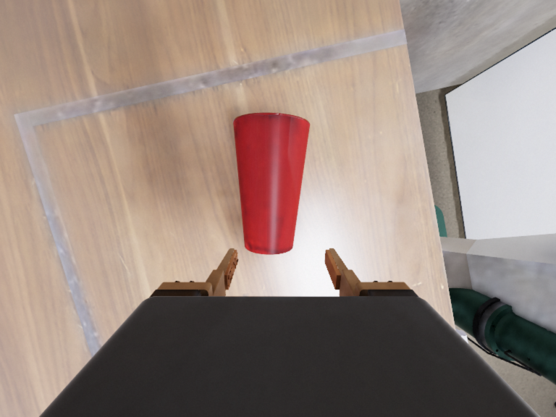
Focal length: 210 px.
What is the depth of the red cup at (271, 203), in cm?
20.0
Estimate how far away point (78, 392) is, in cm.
5.9
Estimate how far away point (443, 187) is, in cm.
116.5
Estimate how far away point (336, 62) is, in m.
0.259
